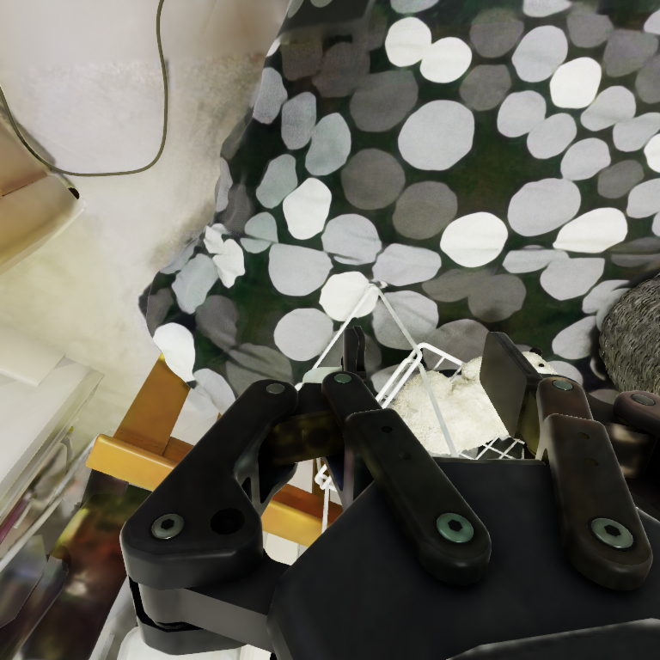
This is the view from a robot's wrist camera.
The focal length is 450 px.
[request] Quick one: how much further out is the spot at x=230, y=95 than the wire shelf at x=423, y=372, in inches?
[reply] by 28.1 inches
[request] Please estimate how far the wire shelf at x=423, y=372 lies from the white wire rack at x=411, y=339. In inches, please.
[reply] About 2.0 inches.
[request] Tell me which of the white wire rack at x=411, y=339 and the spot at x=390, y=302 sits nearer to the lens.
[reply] The white wire rack at x=411, y=339 is closer.
